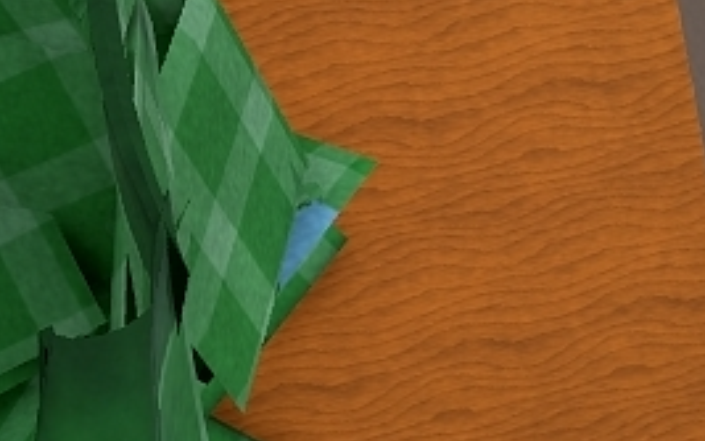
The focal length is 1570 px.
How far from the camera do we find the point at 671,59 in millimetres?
546

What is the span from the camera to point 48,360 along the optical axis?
156 millimetres

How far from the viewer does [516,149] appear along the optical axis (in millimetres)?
534

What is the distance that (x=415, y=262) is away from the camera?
528 mm

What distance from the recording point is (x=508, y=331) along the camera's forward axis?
54.1cm

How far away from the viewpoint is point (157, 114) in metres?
0.351

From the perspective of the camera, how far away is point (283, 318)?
0.507 m
